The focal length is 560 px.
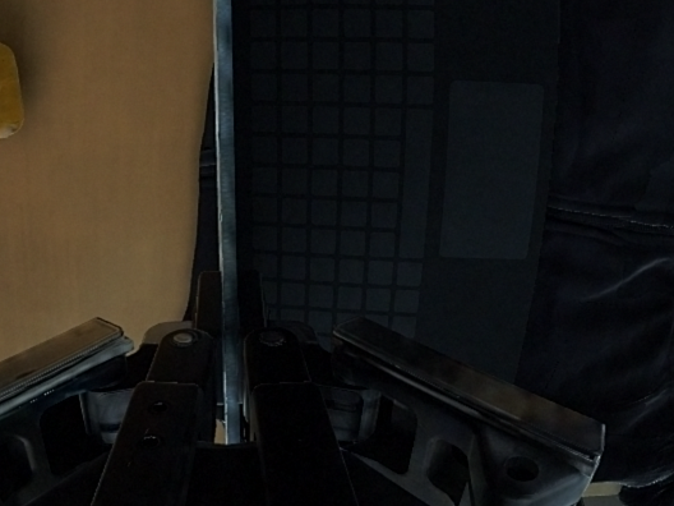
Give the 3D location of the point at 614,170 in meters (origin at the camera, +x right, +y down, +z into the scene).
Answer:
(0.174, -0.044, 0.319)

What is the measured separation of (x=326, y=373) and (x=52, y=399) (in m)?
0.056

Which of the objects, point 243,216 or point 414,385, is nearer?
point 414,385

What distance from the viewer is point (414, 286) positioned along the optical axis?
1.143 ft

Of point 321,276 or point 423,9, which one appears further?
point 321,276

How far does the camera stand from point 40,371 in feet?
0.300

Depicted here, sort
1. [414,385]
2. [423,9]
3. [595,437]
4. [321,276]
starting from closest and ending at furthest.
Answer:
[595,437] < [414,385] < [423,9] < [321,276]

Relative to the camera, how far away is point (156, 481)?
72mm

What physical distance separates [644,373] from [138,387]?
0.380 m

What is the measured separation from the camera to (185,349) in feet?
0.368

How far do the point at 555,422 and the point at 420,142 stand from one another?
0.243 metres

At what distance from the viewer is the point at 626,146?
0.312 meters

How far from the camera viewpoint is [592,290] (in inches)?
13.79

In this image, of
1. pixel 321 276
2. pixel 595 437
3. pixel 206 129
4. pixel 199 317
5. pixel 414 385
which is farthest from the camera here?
pixel 321 276

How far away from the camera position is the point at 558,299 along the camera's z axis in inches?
14.00

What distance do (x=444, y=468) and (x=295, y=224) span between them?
0.242 meters

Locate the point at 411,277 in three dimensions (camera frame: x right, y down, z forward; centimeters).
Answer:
(4.6, 1.6, 34.6)

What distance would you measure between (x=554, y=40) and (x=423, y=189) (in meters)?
0.116

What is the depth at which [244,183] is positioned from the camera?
332 millimetres

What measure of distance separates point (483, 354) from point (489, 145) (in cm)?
13.8

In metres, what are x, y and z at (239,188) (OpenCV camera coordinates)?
(-0.059, -0.039, 0.333)

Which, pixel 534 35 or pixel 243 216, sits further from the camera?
pixel 243 216

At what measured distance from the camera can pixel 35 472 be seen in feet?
0.309
